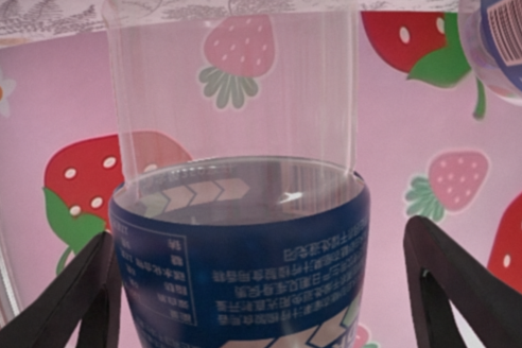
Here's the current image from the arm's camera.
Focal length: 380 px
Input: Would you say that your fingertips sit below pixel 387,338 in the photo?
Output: No.
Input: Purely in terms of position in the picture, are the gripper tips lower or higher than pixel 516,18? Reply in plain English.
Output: The gripper tips are lower in the picture.
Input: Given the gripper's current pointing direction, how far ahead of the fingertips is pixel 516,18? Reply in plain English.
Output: 0.009 meters forward.
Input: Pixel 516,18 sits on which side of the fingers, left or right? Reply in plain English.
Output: I'd say right.
